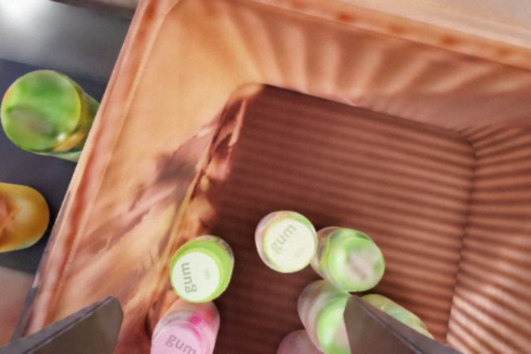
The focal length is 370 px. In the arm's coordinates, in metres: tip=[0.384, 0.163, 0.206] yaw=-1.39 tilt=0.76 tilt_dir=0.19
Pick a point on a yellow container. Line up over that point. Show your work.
Yellow container: at (27, 220)
Where the gripper would land: (242, 244)
Error right in the picture ≈ -0.187 m
Error up in the picture ≈ 0.023 m
Picture right, in the arm's axes = (cos(yaw), sin(yaw)) = (cos(-1.39), sin(-1.39)) = (0.180, -0.984)
Picture up, in the arm's axes = (-sin(yaw), cos(yaw)) = (0.984, 0.180)
Move = error right · picture right + error up · picture up = -0.187 · (0.180, -0.984) + 0.023 · (0.984, 0.180) = (-0.011, 0.188) m
New position = tip + move = (0.384, 0.163) + (-0.011, 0.188) = (0.373, 0.351) m
Length of the move = √((-0.011)² + 0.188²) = 0.188 m
Lined up to begin with (within 0.02 m)? 0.188 ≥ 0.02, so no
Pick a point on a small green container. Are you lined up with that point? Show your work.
Small green container: at (214, 242)
Where the gripper would land: (242, 244)
Error right in the picture ≈ -0.022 m
Error up in the picture ≈ 0.007 m
Picture right, in the arm's axes = (cos(yaw), sin(yaw)) = (cos(-1.39), sin(-1.39)) = (0.180, -0.984)
Picture up, in the arm's axes = (-sin(yaw), cos(yaw)) = (0.984, 0.180)
Move = error right · picture right + error up · picture up = -0.022 · (0.180, -0.984) + 0.007 · (0.984, 0.180) = (0.003, 0.023) m
New position = tip + move = (0.384, 0.163) + (0.003, 0.023) = (0.387, 0.186) m
Length of the move = √(0.003² + 0.023²) = 0.023 m
Lined up (within 0.02 m)? 0.023 ≥ 0.02, so no
